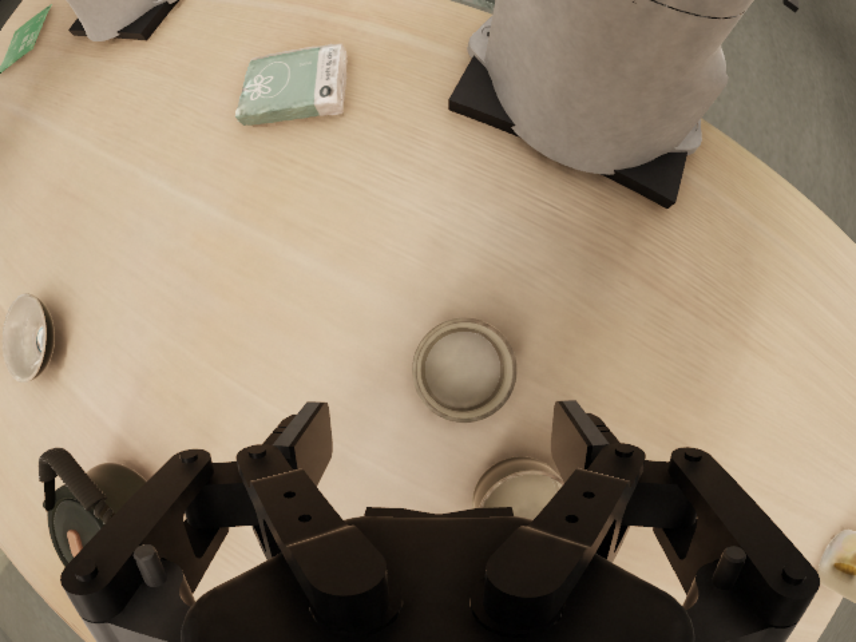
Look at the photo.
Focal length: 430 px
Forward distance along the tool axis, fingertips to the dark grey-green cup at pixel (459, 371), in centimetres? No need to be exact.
11 centimetres
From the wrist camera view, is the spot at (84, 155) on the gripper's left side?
yes
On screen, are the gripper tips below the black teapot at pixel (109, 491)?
no
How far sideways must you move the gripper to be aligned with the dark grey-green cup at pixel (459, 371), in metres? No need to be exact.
right by 0.01 metres
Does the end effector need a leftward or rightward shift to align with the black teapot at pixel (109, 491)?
left
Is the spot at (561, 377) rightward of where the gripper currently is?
yes
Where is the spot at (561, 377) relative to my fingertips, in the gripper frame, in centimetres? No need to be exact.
right by 7 centimetres, down by 2 centimetres, forward by 11 centimetres
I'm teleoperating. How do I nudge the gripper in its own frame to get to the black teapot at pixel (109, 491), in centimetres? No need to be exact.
left by 22 centimetres, down by 9 centimetres, forward by 4 centimetres
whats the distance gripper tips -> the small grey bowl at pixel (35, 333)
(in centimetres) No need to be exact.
38 centimetres
